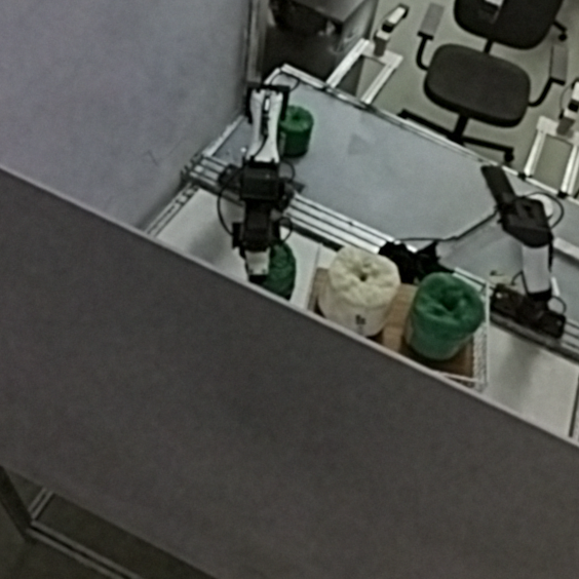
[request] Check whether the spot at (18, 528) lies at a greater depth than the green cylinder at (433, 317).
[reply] Yes
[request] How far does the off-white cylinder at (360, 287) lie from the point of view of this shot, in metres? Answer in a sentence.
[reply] It's roughly 1.00 metres from the lens.
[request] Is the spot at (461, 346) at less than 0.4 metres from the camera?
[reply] No
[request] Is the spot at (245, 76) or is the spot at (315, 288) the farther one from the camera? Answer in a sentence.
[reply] The spot at (245, 76) is farther.
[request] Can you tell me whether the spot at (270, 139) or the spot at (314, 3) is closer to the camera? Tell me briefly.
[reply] The spot at (270, 139), by the look of it.
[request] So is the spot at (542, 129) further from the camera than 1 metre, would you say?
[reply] Yes
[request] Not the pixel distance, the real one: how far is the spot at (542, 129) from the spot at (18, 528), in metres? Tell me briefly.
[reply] Roughly 1.92 metres.
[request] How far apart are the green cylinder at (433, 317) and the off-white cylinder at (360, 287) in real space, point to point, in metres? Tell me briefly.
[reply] roughly 0.12 metres
